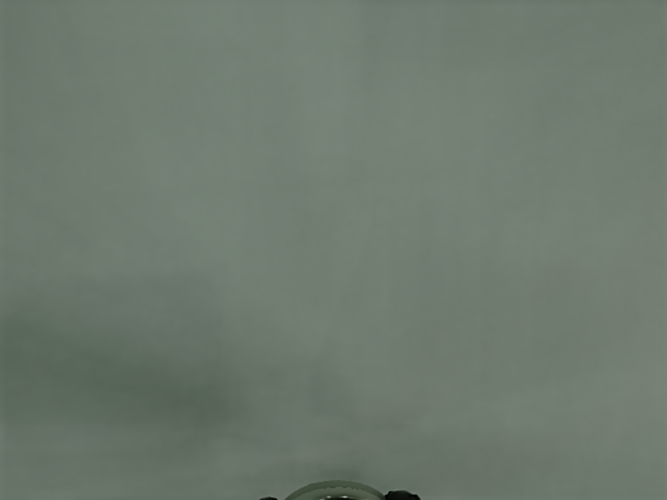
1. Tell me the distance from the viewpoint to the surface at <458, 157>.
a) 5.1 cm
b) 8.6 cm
b
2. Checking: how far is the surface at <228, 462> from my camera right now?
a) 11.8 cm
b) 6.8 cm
a
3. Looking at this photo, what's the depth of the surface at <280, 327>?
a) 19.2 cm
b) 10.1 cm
b
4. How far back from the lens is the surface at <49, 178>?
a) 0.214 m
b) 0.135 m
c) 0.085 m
c
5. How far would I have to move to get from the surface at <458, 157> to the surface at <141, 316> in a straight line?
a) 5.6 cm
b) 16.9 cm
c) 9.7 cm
a
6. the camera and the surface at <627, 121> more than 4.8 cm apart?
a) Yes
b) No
a
